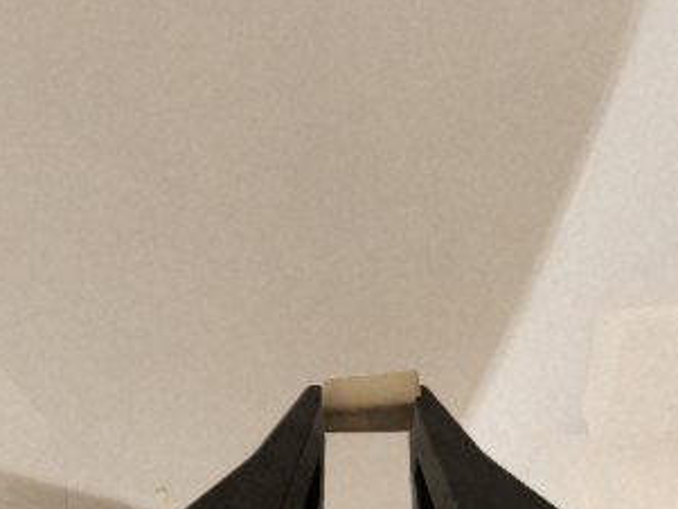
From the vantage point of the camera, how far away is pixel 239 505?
6.3 centimetres

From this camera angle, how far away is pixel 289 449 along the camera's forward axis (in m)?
0.079

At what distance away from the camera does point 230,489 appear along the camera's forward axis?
67 mm

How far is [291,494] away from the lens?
69 millimetres

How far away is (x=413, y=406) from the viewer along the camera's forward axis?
0.101m

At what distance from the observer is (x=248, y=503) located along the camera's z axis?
0.063 metres

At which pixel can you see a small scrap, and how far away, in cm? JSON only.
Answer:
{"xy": [354, 395], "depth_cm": 10.4}
